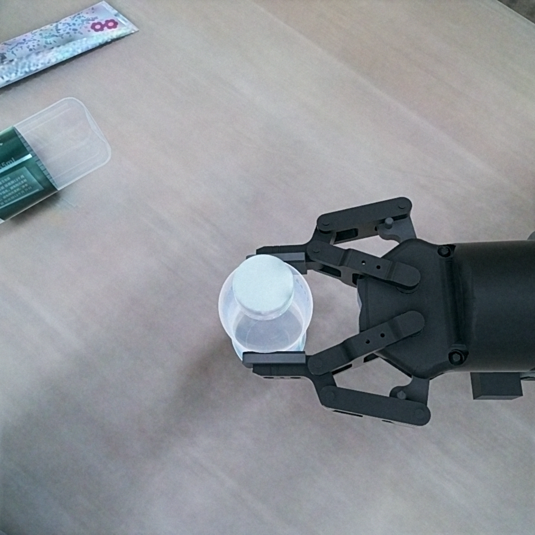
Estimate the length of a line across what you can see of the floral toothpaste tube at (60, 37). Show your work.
True size ≈ 3.8 cm
Edges: (54, 22), (69, 57)
Apparent size = √((69 − 54)² + (57 − 22)²) = 38 px
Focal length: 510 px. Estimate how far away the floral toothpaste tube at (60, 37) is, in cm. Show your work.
Depth = focal length × true size ÷ apparent size = 510 × 3.8 ÷ 38 = 51.0 cm
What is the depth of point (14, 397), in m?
0.419
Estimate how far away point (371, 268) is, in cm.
29.6
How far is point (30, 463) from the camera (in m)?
0.404
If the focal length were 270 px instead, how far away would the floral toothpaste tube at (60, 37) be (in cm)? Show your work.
Depth = focal length × true size ÷ apparent size = 270 × 3.8 ÷ 38 = 27.0 cm
